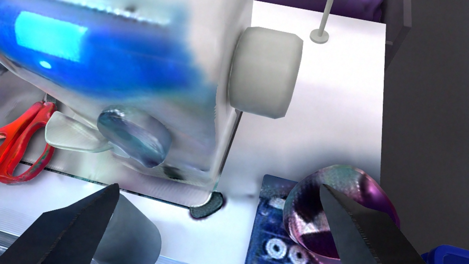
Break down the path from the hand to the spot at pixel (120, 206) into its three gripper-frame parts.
Left: 8.6 centimeters, down: 7.3 centimeters and forward: 9.8 centimeters
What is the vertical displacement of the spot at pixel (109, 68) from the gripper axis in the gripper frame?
Up: 3.7 centimeters
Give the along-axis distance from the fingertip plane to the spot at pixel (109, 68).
10.3 centimeters
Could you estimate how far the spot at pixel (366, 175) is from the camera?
37.4 centimeters
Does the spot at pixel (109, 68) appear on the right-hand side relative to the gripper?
Nope
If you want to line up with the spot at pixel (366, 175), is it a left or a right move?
Right
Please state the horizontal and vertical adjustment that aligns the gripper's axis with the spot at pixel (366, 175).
Right: 15.7 centimeters and down: 9.9 centimeters
